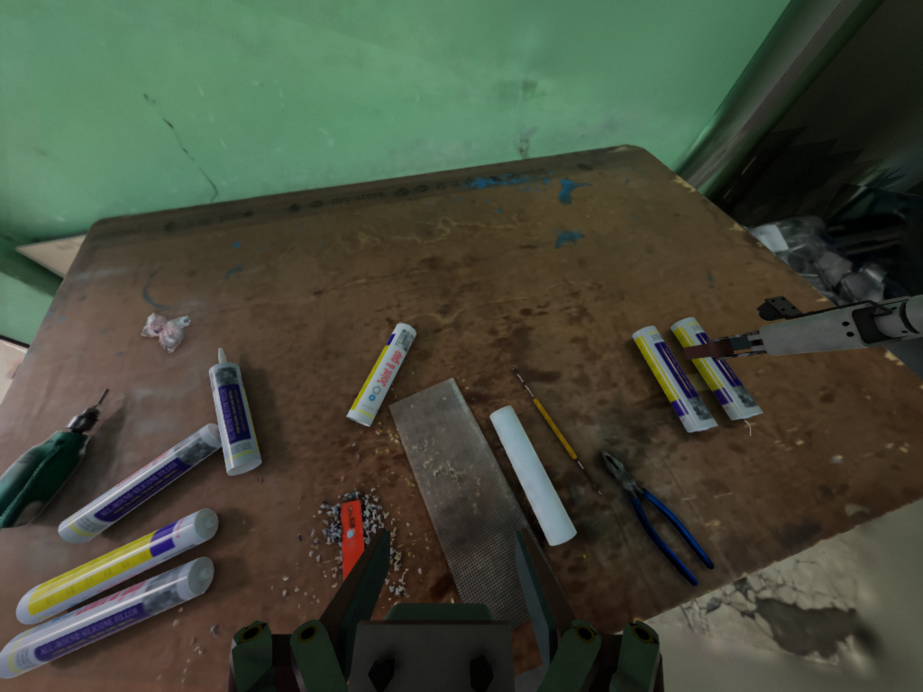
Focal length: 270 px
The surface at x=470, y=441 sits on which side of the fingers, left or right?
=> right
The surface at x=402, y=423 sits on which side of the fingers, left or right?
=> left
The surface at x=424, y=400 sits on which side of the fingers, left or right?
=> left
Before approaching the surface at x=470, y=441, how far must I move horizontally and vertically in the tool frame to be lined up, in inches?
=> 0.9 right, 1.2 down
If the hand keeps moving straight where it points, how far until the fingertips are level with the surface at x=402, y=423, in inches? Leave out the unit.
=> 14.2
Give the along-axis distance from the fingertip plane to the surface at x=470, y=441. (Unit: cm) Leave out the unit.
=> 34.9
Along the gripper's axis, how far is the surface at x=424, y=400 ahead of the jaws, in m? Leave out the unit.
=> 0.378
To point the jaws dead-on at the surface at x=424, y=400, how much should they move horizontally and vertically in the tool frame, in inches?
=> 2.8 left, 1.7 up
